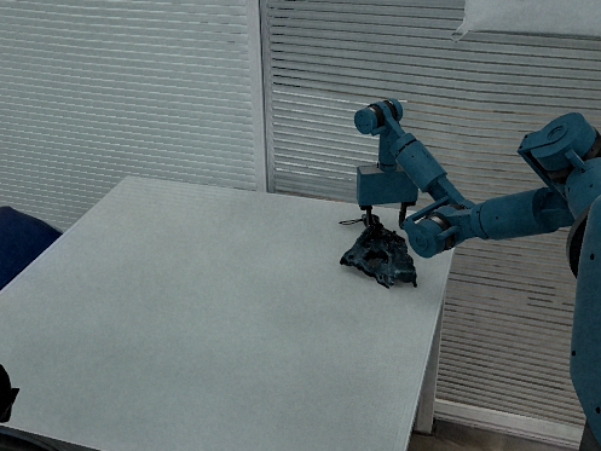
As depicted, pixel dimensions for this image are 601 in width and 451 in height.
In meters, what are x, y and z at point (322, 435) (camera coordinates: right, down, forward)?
(0.039, 0.381, 1.342)

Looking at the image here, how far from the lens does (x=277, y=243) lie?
75.17 inches

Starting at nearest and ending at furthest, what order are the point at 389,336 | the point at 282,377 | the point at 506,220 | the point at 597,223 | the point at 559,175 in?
the point at 597,223, the point at 559,175, the point at 506,220, the point at 282,377, the point at 389,336

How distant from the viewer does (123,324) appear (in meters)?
1.629

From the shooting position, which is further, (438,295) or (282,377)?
(438,295)

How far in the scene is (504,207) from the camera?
1.354m

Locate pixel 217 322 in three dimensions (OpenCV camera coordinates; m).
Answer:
(-0.185, 0.214, 1.631)

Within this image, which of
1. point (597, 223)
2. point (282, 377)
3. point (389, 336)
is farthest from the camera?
point (389, 336)

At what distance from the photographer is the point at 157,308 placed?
5.501 feet

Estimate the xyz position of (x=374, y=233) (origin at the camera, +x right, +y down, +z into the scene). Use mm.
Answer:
(174, 20, 1766)

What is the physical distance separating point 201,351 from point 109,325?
0.232 m

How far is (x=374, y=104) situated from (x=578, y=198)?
64.0 cm

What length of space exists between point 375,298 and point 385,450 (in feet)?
1.485

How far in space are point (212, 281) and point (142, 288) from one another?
16.7cm

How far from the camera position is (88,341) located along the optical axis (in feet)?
5.183

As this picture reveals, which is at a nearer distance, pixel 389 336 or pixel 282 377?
pixel 282 377

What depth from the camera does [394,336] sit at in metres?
1.580

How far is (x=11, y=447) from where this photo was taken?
3.356 ft

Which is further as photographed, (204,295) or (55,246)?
(55,246)

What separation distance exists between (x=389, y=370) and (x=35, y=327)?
782 mm

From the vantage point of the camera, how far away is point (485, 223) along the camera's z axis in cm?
139.1

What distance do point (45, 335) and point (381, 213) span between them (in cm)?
93.2

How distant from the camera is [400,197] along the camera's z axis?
176.6 centimetres
